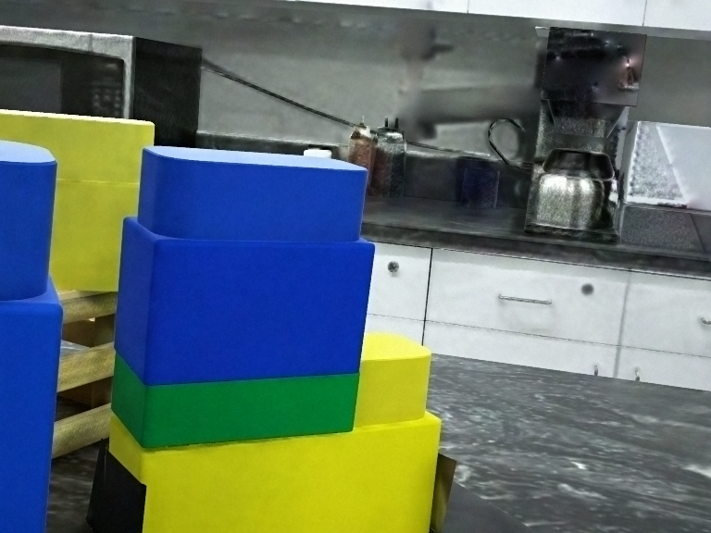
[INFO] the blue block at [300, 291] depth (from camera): 10.0 in
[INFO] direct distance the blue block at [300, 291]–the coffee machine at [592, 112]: 72.7 in
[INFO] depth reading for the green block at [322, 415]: 10.5 in
